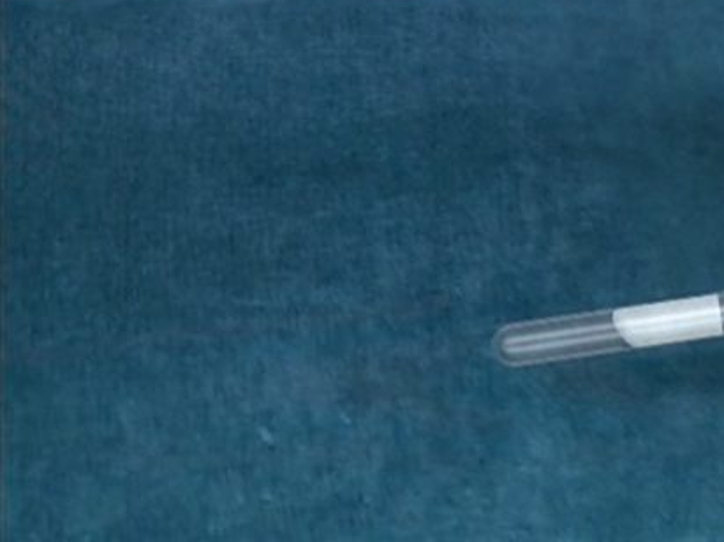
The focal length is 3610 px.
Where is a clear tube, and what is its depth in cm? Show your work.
Location: (603, 329)
Endpoints: (699, 295), (705, 339)
Span in pixels = sqrt((705 - 699)^2 + (339 - 295)^2) = 44 px
True span ≈ 2.0 cm
Depth = focal length * true span / span in pixels = 3610 * 2.0 / 44 = 164.1 cm
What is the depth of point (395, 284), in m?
1.714
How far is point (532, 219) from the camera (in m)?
1.724
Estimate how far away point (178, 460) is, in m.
1.687
